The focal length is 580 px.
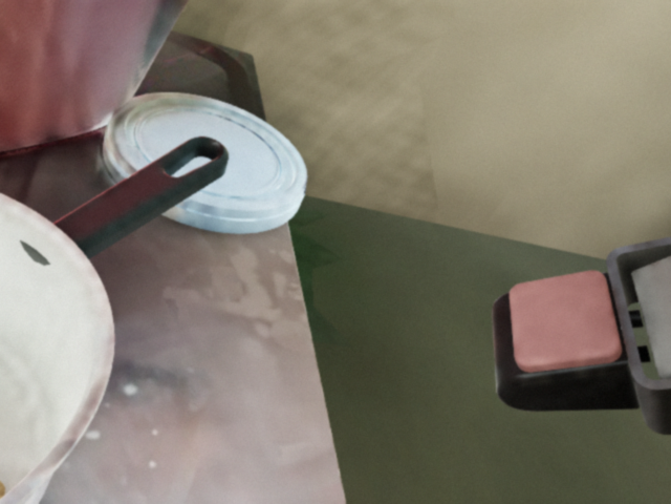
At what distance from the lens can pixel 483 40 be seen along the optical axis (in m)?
1.914

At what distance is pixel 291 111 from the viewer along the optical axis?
1.952m

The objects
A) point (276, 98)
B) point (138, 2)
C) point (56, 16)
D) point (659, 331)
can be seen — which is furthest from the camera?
point (276, 98)

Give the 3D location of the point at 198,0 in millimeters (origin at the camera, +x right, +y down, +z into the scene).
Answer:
(-390, -715, 1656)

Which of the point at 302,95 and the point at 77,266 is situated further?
the point at 302,95

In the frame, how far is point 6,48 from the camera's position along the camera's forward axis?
11.72 inches

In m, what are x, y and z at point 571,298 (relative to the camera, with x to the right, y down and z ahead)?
(0.050, 0.010, 0.126)

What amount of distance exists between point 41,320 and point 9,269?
0.026 m

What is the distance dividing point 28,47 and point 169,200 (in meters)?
0.114

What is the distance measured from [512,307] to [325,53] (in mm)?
1821

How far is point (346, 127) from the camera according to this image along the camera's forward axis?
203.4cm

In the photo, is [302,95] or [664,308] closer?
[664,308]

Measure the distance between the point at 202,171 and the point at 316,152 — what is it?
5.890 ft

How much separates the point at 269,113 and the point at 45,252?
1762 millimetres

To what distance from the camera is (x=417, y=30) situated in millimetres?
1848

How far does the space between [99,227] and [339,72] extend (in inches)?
67.98

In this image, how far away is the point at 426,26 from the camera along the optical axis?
1844mm

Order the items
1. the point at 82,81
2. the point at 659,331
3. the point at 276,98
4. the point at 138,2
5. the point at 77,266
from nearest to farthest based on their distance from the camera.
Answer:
the point at 659,331
the point at 77,266
the point at 138,2
the point at 82,81
the point at 276,98

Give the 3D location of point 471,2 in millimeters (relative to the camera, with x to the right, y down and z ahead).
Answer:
(420, -771, 1820)

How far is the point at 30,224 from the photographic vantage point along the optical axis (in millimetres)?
242

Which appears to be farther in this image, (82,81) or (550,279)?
(82,81)

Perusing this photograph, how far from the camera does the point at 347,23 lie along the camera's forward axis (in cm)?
178.7

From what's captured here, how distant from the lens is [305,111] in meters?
1.962
